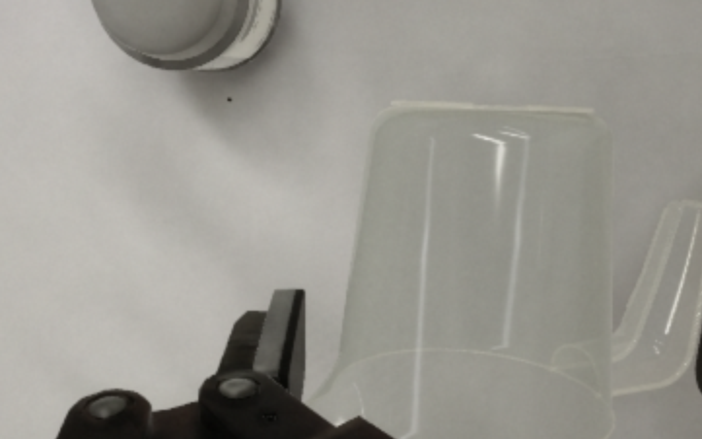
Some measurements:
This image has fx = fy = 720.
In this image, the depth of the clear plastic cup at (448, 257) is roughly 17.3 cm.
Relative to the camera, the spot at (39, 352) sits at a depth of 25.3 cm.
distance from the clear plastic cup at (448, 257) to the spot at (599, 41) is roughly 10.1 cm
The spot at (70, 327) appears at a camera distance of 25.0 cm.
The direct distance between the spot at (70, 327) and the spot at (39, 352) works out to 1.6 cm.
The actual distance between the spot at (244, 150) and the spot at (300, 16) is close to 4.6 cm.
The straight-line distance between the spot at (193, 373) and the spot at (30, 263) is 6.8 cm.
